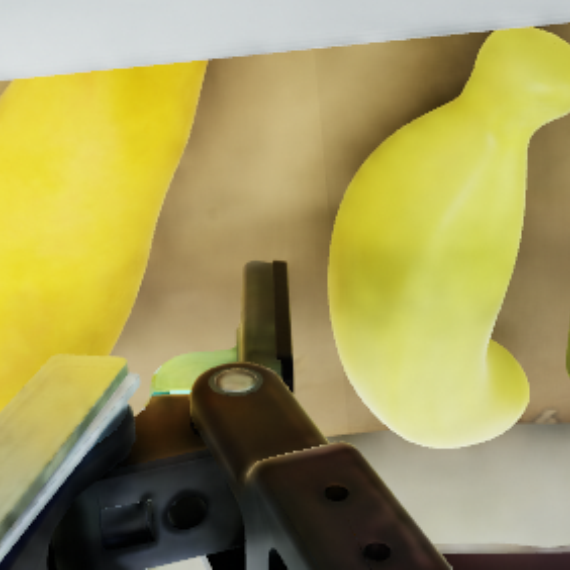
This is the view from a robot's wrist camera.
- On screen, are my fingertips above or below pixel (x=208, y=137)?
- Below
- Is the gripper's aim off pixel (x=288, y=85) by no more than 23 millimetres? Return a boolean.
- False
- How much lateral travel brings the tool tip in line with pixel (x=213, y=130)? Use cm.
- Left 3.6 centimetres
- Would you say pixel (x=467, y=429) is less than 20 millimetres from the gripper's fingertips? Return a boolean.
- False
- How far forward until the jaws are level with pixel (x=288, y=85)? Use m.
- 0.007 metres
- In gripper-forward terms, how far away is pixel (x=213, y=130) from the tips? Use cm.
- 1.0 centimetres
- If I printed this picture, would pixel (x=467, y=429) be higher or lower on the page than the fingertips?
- Lower
